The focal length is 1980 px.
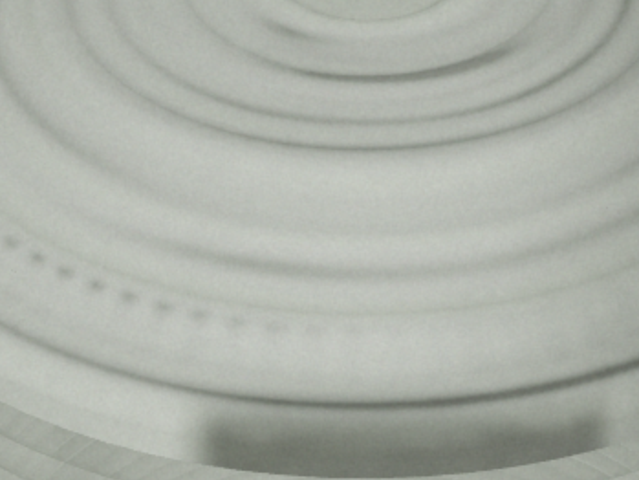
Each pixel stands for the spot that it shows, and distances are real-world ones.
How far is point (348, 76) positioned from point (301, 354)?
1.02 inches

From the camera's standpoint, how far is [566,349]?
0.138 metres

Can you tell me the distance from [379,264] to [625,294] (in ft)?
0.058

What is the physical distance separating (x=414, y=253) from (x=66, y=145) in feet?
0.094

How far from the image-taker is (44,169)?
5.89 inches

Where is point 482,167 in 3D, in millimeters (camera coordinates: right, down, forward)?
(12, -5, 145)

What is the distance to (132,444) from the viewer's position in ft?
0.449

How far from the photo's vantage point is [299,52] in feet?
0.512

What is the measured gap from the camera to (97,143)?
0.150m

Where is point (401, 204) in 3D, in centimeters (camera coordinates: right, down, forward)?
(0.6, -0.3, 14.3)

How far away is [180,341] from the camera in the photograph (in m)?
0.139

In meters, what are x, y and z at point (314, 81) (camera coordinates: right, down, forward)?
(0.000, -0.012, 0.152)

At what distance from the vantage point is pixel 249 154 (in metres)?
0.146

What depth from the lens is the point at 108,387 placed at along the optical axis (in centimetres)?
13.7

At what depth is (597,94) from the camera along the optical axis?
5.92 inches
